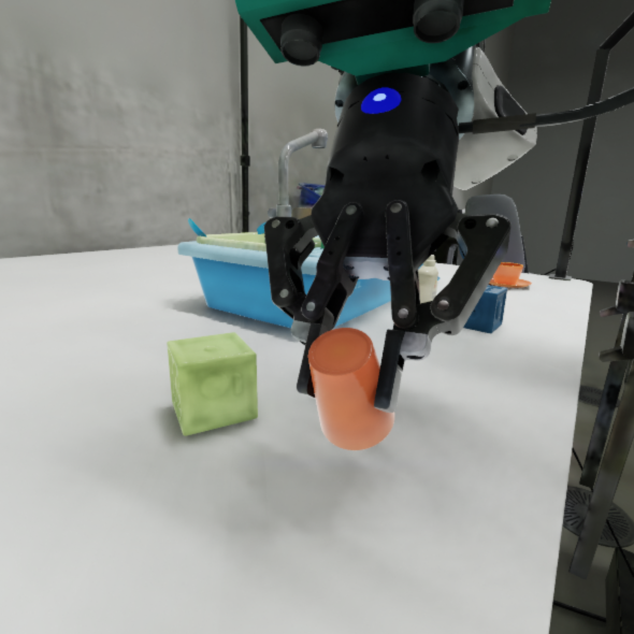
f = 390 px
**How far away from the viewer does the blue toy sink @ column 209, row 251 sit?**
535 millimeters.

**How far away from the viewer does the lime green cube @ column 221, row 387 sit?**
277 millimeters.

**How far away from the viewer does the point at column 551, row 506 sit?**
217 millimeters.

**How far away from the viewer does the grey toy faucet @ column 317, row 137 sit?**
720 millimeters.

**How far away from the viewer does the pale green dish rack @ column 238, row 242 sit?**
523 millimeters.

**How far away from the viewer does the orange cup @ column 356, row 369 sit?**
169 millimeters.

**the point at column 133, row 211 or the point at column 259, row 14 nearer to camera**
The point at column 259, row 14.

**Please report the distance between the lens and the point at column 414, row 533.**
198 millimeters.

